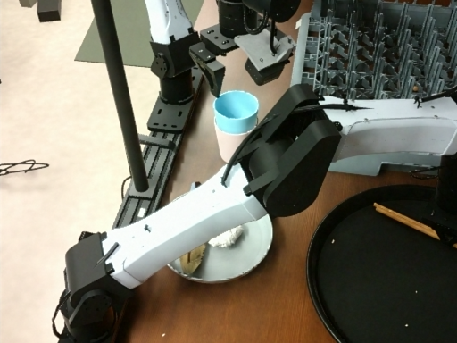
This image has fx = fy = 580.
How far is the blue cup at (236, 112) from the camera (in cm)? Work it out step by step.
Real size ~ 7.0 cm
Opposite edges: (215, 112), (257, 112)
Apparent size = 257 - 215 = 42 px
Distance from the camera = focal length * real size / apparent size = 580 * 7.0 / 42 = 96.7 cm
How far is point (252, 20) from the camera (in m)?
0.823
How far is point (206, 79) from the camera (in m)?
0.891
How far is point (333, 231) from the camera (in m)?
0.922
